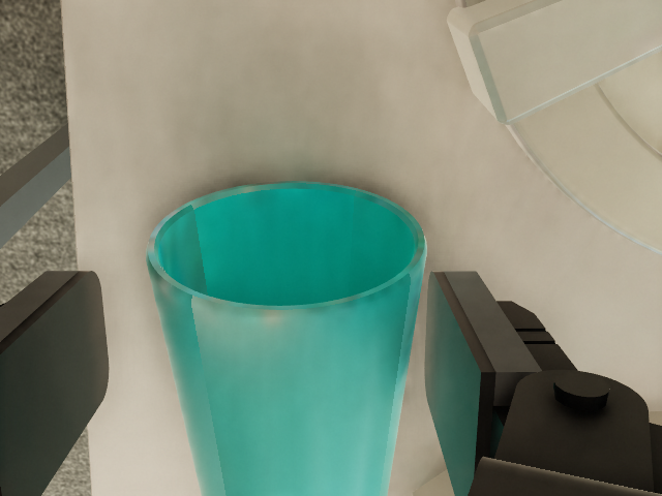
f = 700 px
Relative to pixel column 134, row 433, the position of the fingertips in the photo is higher.
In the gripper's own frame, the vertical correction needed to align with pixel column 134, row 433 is 3.3 centimeters down.
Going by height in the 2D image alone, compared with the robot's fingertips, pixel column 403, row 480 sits lower.
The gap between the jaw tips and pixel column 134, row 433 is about 5.1 centimeters.
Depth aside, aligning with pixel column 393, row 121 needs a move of 2.1 centimeters right and 3.1 centimeters up.
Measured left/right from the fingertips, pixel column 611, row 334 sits 6.4 centimeters right.
